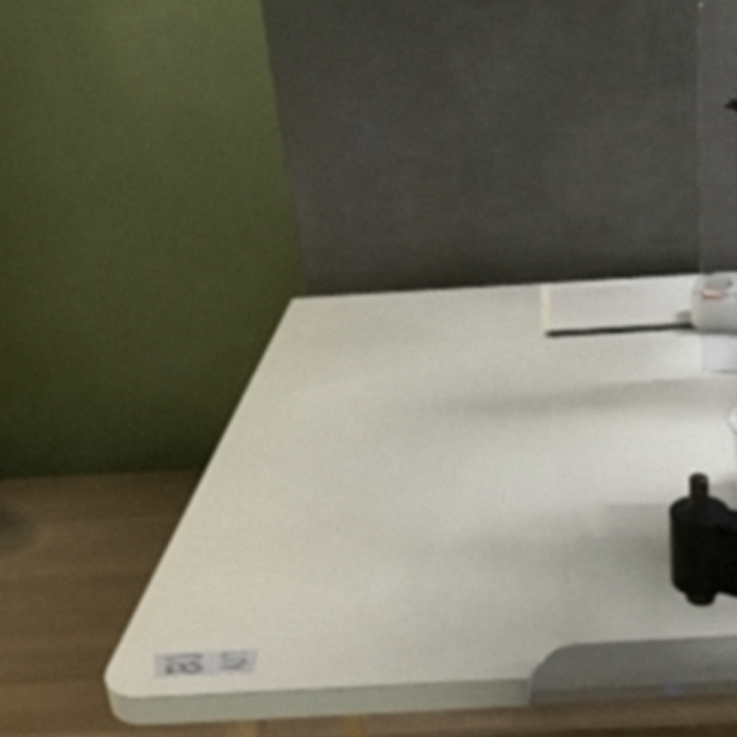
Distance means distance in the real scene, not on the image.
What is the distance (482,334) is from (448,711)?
755 millimetres

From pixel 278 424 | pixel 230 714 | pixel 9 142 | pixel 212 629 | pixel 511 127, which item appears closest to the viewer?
pixel 230 714

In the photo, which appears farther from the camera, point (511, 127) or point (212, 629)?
point (511, 127)

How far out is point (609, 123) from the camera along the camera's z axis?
1498 mm

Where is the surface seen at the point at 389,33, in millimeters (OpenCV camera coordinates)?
(26, -413, 1486)

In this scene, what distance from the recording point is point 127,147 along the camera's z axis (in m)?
2.436

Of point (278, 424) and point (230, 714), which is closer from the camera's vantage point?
point (230, 714)

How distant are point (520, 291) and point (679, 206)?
237 millimetres

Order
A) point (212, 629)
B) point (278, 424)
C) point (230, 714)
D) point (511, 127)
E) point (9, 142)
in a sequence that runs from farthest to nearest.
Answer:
point (9, 142), point (511, 127), point (278, 424), point (212, 629), point (230, 714)

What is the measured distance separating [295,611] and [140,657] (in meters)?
0.119

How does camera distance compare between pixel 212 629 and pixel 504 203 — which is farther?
pixel 504 203

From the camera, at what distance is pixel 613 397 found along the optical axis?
1.245 metres

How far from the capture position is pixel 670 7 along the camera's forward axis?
4.667 ft

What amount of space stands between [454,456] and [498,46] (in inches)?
22.44

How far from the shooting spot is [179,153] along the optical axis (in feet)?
7.961

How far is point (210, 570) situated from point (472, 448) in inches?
10.98

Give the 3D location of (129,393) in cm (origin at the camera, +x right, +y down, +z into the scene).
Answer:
(-49.4, 4.8, 267.5)

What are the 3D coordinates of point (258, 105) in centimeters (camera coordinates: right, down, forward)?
(-20.8, -50.7, 236.1)

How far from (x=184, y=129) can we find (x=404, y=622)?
1634 mm

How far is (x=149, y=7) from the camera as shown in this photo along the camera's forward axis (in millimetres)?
2310

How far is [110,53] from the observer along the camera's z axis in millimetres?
2360

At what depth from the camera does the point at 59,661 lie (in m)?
2.189

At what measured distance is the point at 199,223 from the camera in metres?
2.484
